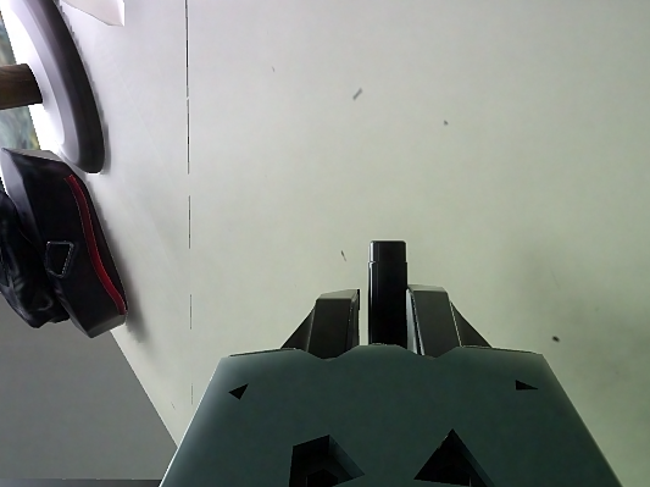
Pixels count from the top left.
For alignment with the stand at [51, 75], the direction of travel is left.
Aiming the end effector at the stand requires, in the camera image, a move up.
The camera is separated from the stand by 378 mm.
